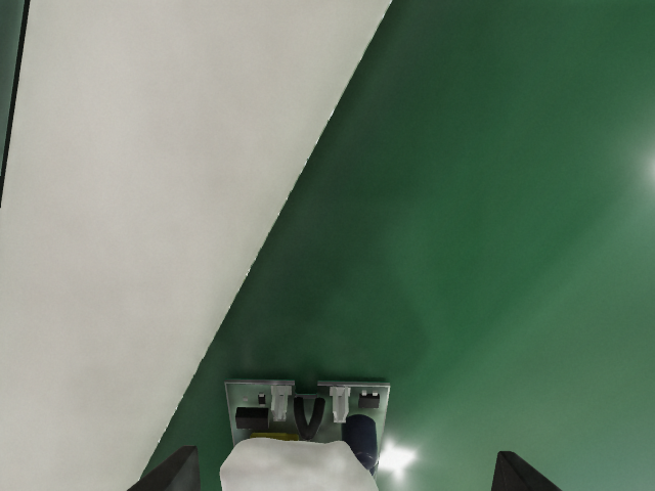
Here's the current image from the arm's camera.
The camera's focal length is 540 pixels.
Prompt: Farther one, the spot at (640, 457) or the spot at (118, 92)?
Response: The spot at (640, 457).

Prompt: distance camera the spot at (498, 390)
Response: Approx. 12.5 cm.

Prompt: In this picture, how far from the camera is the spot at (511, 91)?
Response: Approx. 8.1 cm.

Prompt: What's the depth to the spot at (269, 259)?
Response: Approx. 10.1 cm.

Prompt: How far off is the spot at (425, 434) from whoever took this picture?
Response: Approx. 13.5 cm.

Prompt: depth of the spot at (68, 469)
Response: Approx. 13.6 cm.

